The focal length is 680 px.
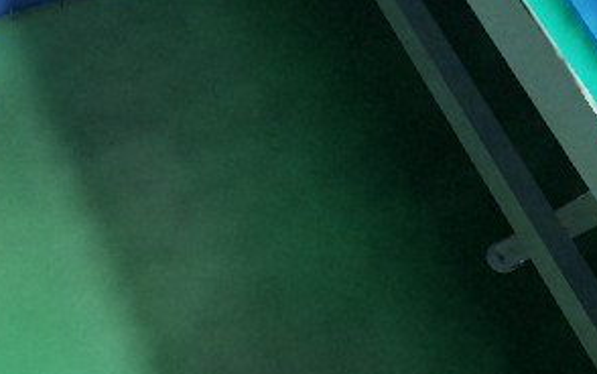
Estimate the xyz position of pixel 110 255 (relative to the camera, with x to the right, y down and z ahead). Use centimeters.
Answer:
(-28.2, 10.2, 98.7)

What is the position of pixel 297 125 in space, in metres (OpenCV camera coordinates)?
(-0.005, -0.104, 1.147)

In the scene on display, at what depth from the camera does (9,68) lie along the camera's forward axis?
1059 mm

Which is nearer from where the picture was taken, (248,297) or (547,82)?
(547,82)

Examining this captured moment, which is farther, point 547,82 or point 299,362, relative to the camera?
point 299,362

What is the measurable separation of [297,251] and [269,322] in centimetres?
12.2

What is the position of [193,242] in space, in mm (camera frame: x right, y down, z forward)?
(-162, 86, 1026)

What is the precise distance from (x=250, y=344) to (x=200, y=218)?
20.7cm

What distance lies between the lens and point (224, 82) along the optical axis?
114.5cm

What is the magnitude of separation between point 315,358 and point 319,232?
0.20 m

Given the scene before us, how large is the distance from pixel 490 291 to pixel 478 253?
6.3cm

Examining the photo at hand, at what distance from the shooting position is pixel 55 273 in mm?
956

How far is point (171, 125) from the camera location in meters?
1.09

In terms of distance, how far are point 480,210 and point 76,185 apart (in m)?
0.66

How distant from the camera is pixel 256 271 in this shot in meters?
1.03

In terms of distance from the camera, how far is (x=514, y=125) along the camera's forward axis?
1.25 meters

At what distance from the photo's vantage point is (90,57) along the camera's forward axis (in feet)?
3.61

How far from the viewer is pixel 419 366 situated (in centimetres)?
104.1

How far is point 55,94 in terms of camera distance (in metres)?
1.06

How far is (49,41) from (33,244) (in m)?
0.36
